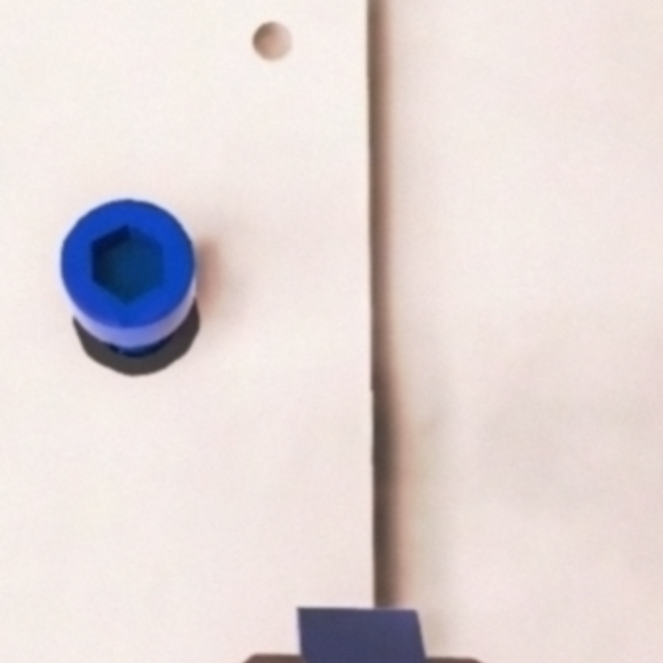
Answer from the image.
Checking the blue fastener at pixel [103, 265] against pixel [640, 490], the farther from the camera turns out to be pixel [640, 490].
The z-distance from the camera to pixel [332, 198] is 15.4 centimeters.
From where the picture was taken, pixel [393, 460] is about 15.9 centimeters away.
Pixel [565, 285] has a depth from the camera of 16.3 centimeters.
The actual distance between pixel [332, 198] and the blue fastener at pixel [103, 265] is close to 2.8 centimeters.
